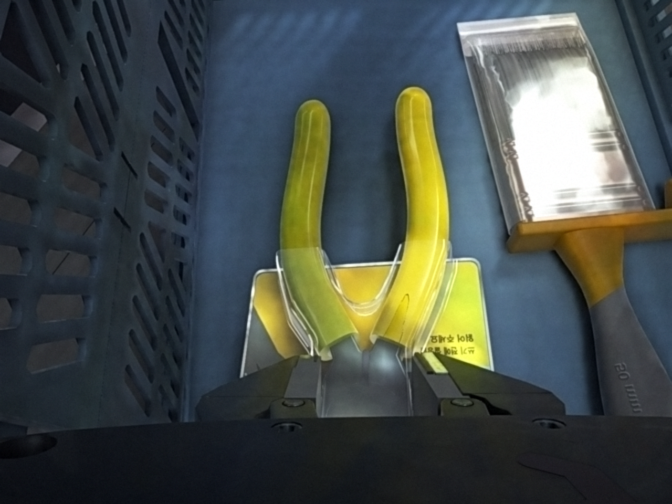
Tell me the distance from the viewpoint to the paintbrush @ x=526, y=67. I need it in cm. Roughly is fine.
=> 21 cm
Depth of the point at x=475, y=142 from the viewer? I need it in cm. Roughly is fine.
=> 22 cm
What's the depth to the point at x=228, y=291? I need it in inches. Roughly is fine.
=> 8 in
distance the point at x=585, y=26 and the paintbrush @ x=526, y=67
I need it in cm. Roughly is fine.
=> 5 cm
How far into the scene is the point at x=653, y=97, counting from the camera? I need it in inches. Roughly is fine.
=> 9 in
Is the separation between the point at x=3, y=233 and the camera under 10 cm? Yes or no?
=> Yes
